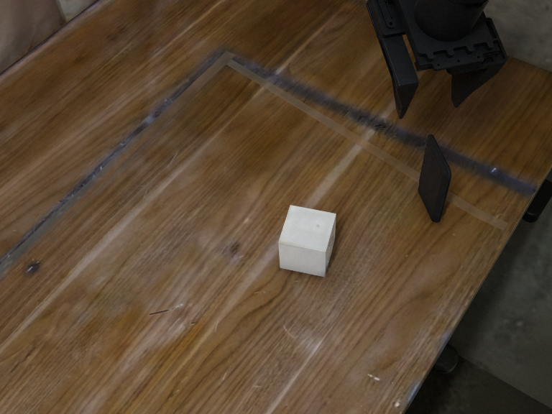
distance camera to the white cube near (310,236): 76.0 centimetres
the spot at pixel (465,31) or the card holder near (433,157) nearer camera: the spot at pixel (465,31)
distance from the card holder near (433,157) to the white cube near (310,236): 16.6 centimetres
